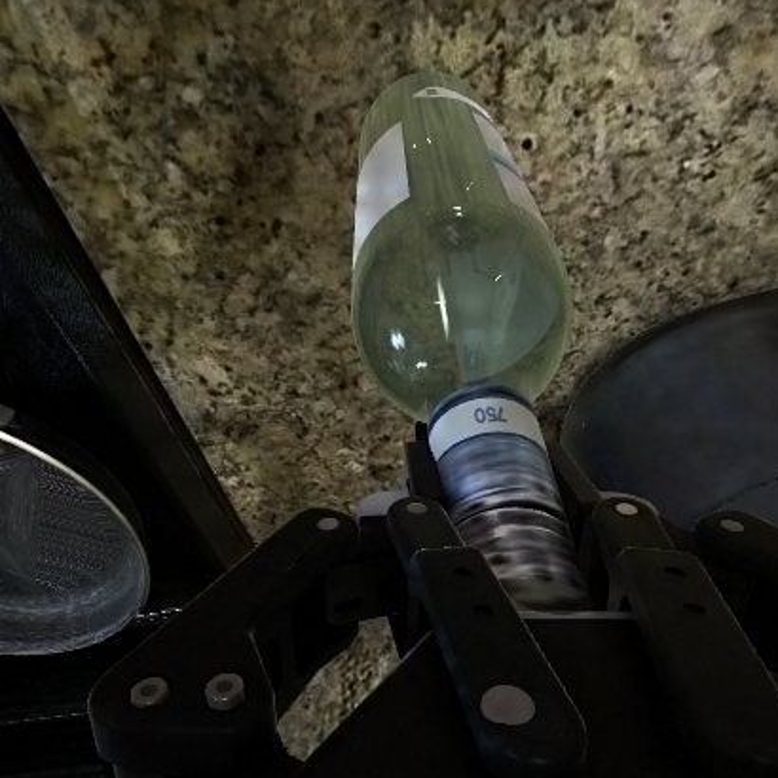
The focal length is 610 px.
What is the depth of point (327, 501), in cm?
54.7
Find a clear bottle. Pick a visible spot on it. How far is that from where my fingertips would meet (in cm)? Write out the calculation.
Where the fingertips would meet: pixel (479, 471), depth ≈ 16.9 cm
Clear bottle: pixel (433, 145), depth ≈ 23.1 cm
Forward = object depth − fingertip depth = 23.1 − 16.9 = 6.2 cm
Right of the fingertips ≈ -0.6 cm
Down from the fingertips ≈ -12.2 cm
Straight-line distance = √(forward² + right² + down²) = √(6.2² + (-0.6)² + (-12.2)²) = 13.7 cm
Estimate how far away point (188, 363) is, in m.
0.45
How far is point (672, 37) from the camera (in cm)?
31.4
